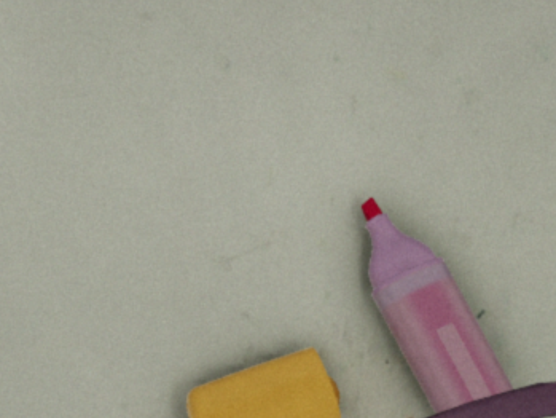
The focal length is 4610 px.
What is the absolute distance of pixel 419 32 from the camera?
1387mm

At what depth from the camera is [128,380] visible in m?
1.342

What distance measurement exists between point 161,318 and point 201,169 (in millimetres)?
48

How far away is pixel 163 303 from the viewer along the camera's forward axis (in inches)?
53.18

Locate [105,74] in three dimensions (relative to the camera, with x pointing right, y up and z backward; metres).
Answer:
(-0.051, 0.040, -1.373)

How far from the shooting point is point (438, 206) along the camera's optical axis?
1370mm

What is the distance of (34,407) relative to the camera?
52.62 inches

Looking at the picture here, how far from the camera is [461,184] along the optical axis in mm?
1373

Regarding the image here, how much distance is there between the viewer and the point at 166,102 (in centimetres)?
137.2

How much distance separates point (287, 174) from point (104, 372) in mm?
83

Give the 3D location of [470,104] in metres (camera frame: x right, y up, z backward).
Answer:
(0.058, 0.031, -1.381)

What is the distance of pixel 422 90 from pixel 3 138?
127 millimetres

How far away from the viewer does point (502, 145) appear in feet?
4.521

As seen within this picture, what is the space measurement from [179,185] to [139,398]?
67 millimetres
